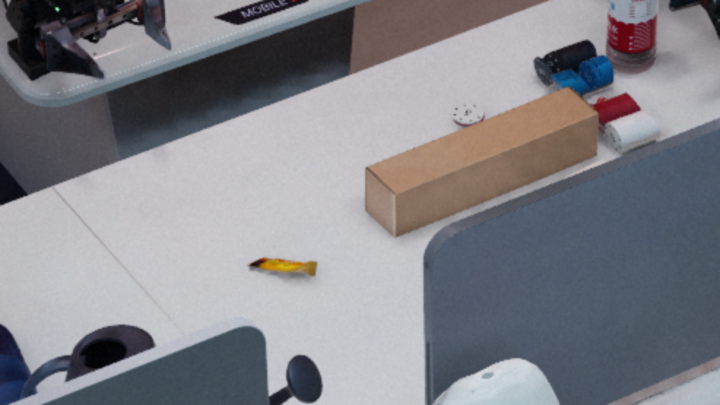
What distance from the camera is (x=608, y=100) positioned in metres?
4.39

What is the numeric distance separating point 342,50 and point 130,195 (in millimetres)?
659

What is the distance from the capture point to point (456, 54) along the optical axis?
4.54 metres

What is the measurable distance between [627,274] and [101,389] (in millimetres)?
649

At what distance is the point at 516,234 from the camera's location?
3742 millimetres

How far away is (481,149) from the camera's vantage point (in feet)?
13.99

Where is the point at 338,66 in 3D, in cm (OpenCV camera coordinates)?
(-3.0, -18.6, 490.6)

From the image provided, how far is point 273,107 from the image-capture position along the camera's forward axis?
4.45 metres

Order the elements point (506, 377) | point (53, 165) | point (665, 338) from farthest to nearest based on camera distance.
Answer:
point (53, 165), point (665, 338), point (506, 377)

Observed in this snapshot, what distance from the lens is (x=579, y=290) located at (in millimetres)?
3841

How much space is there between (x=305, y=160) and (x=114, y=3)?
11.81 inches

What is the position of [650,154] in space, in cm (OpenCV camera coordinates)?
(30.7, -5.1, 379.2)

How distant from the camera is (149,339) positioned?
383.6 cm

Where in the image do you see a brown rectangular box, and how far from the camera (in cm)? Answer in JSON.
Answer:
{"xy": [525, 142], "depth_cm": 427.6}

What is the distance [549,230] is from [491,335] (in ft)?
0.43

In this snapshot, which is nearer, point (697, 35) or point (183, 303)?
point (183, 303)

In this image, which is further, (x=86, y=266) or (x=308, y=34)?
(x=308, y=34)

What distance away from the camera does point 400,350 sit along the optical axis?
13.391ft
